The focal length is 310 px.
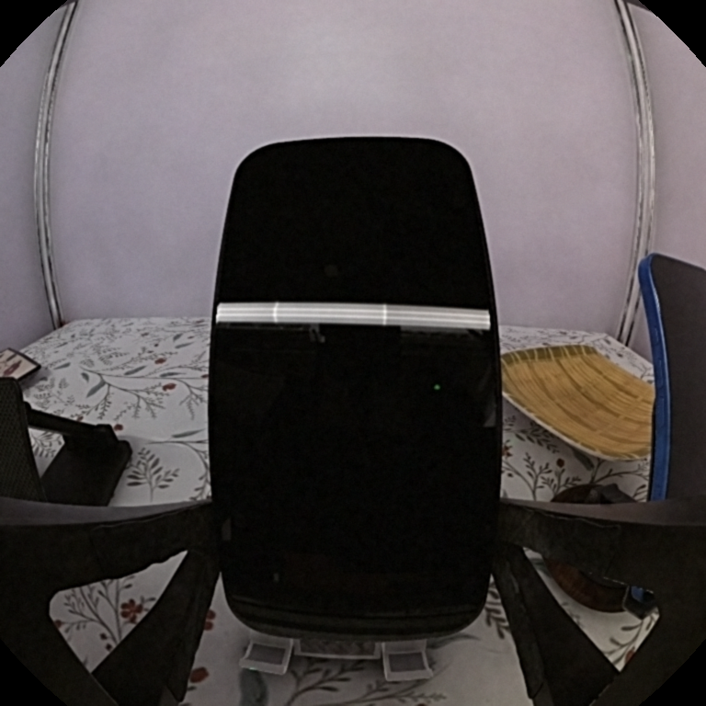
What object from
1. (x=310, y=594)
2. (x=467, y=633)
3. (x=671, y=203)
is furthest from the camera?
(x=671, y=203)

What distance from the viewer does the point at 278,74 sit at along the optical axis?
327 mm

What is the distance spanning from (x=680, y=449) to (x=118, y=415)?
1.227 feet

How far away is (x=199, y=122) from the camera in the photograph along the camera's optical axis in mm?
356

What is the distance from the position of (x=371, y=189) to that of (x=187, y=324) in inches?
18.24

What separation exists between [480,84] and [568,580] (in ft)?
1.86

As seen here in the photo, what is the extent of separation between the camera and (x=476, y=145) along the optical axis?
36.4cm

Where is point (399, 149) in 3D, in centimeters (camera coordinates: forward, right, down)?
(7.9, 1.4, -6.0)

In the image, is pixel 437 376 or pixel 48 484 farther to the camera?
pixel 48 484

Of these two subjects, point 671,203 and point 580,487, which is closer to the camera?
point 580,487

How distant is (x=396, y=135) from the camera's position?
36.7 centimetres

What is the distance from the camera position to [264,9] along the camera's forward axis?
267 millimetres

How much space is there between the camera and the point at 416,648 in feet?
0.25

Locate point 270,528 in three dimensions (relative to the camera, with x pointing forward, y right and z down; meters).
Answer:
(0.065, -0.020, 0.042)

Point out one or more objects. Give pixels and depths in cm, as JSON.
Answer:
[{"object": "black phone", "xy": [330, 375], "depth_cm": 7.0}]

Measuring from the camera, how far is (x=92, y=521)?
2.8cm

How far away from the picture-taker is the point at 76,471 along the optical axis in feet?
0.48

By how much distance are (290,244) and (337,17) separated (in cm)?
52.8
